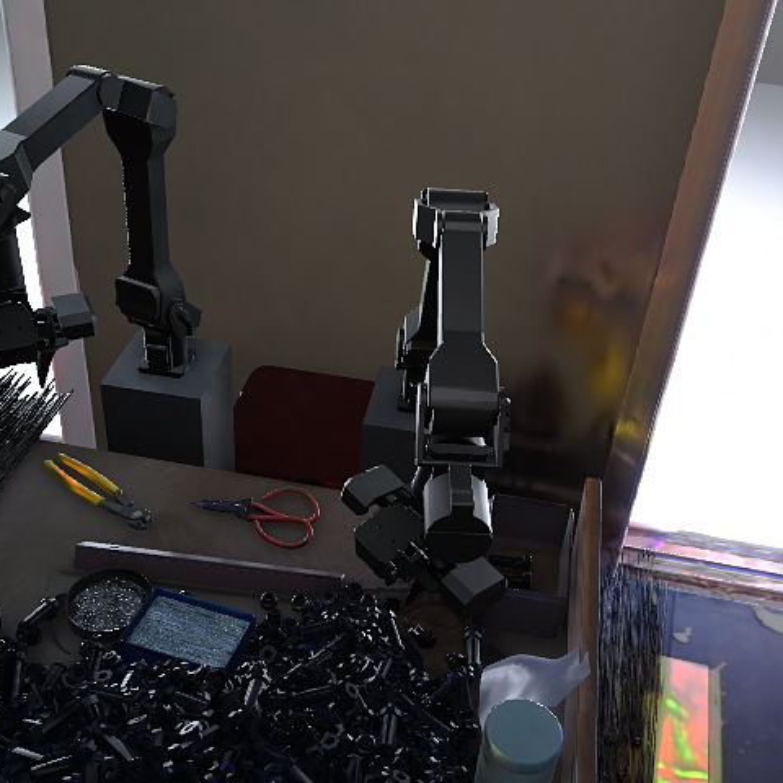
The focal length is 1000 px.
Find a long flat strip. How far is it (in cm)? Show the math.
Position in the image: (250, 573)
Opposite edges: (75, 554), (340, 587)
Size in pixels = sqrt((340 - 75)**2 + (587 - 554)**2) = 267 px
True size ~ 28.6 cm
Depth = focal length * true size / size in pixels = 1000 * 28.6 / 267 = 107.1 cm
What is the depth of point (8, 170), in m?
0.975
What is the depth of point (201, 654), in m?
0.936
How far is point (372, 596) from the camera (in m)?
1.044
